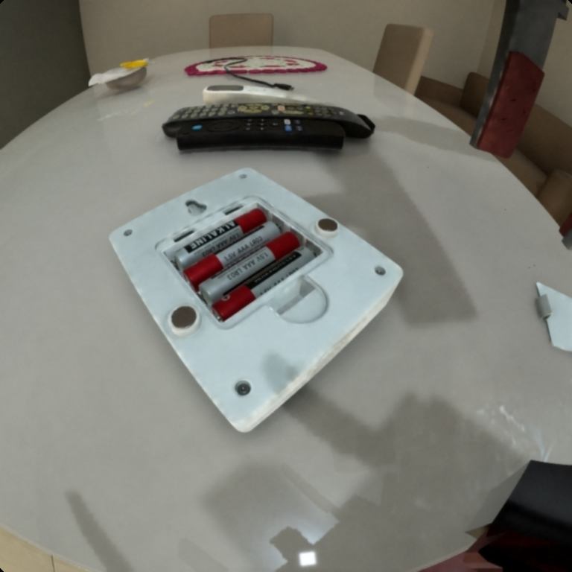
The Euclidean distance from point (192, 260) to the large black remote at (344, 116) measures 220 millimetres.
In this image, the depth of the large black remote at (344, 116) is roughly 230 millimetres.
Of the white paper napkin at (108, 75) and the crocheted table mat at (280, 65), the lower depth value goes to the white paper napkin.
